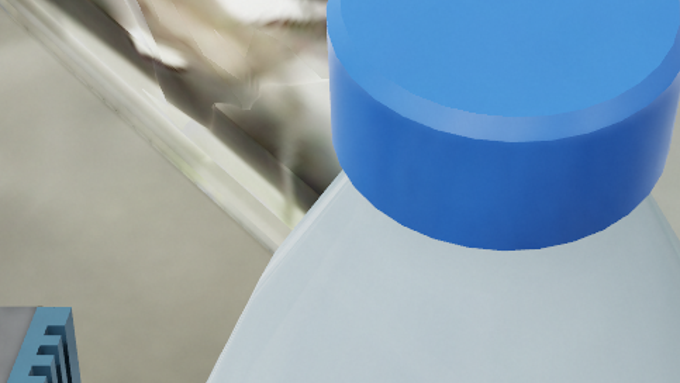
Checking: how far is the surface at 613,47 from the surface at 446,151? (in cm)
1.6 cm
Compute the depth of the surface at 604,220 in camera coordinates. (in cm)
12.2 cm
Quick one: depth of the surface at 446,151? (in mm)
115 mm
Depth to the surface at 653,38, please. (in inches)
4.6 in
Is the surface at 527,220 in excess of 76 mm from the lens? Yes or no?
yes
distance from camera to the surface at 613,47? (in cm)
11.7 cm
